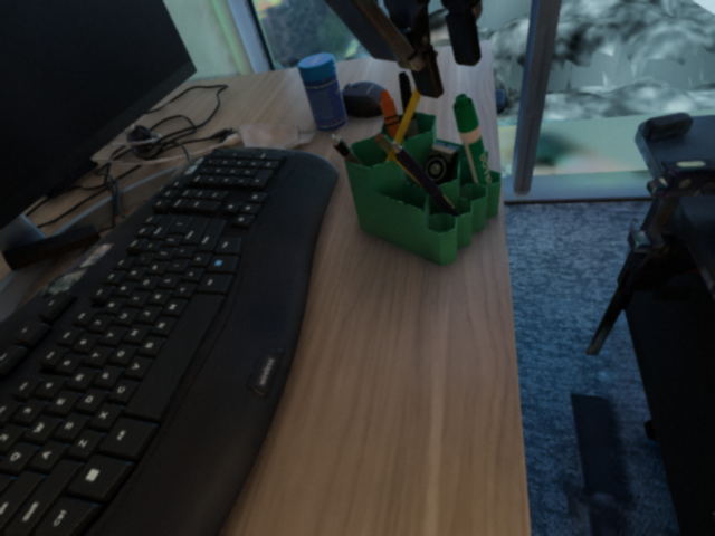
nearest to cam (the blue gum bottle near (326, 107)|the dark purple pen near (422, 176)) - the dark purple pen
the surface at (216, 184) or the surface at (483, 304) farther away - the surface at (216, 184)
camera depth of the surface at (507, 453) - 23.6cm
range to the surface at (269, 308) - 32.5cm
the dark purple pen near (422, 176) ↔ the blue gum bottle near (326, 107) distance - 32.1cm
